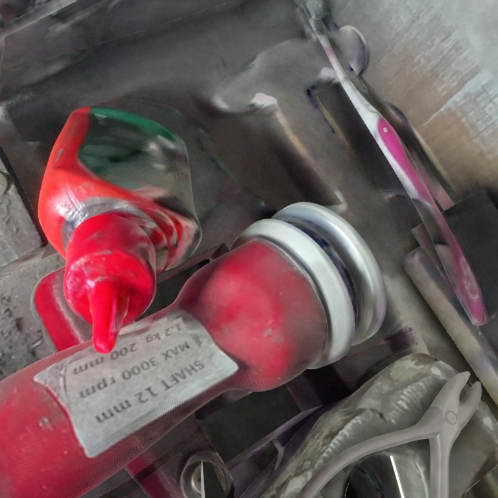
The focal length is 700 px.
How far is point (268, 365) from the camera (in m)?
0.21
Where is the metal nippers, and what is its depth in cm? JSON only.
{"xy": [443, 409], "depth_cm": 23.7}
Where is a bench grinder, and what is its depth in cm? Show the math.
Pixel: (316, 220)
Endpoints: (275, 213), (360, 342)
Apparent size = sqrt((360 - 275)**2 + (342 - 213)**2) = 154 px
Actual size ~ 5.5 cm
Distance from the camera = focal length * actual size / apparent size = 700 * 5.5 / 154 = 25.0 cm
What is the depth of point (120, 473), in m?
0.23
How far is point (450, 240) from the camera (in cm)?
30.4
